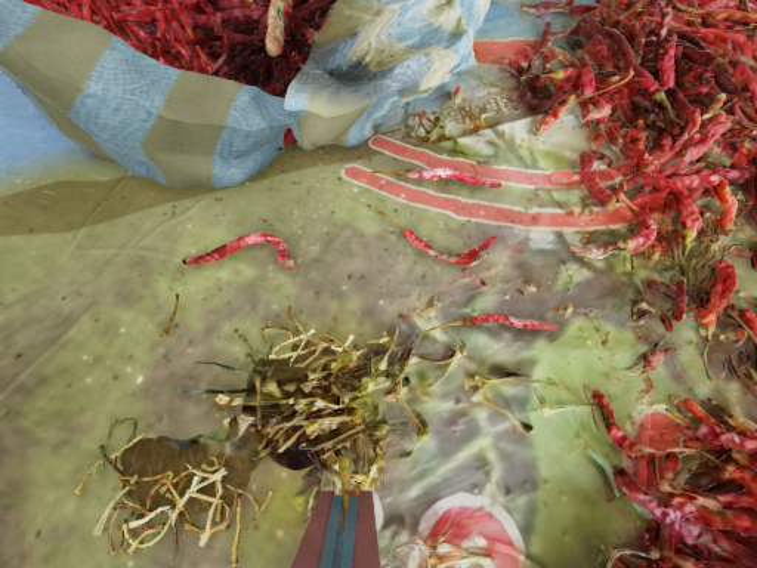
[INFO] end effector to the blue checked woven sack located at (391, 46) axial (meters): 0.26
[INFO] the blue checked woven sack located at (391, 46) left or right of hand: right
